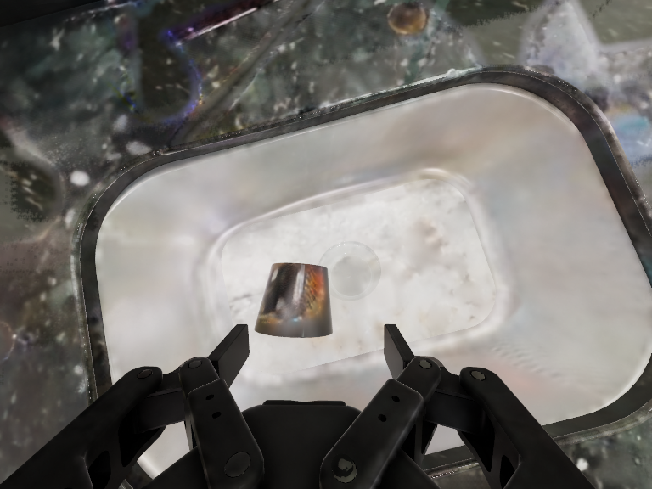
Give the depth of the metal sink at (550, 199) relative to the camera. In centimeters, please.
It's roughly 24.6 centimeters from the lens.
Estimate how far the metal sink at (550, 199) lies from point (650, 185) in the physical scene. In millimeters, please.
roughly 69 millimeters
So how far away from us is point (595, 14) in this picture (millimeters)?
197 millimeters or so.
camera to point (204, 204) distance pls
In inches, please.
Looks like 11.0 inches.
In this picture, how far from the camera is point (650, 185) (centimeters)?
17.8 centimeters.
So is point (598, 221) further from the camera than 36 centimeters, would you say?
No
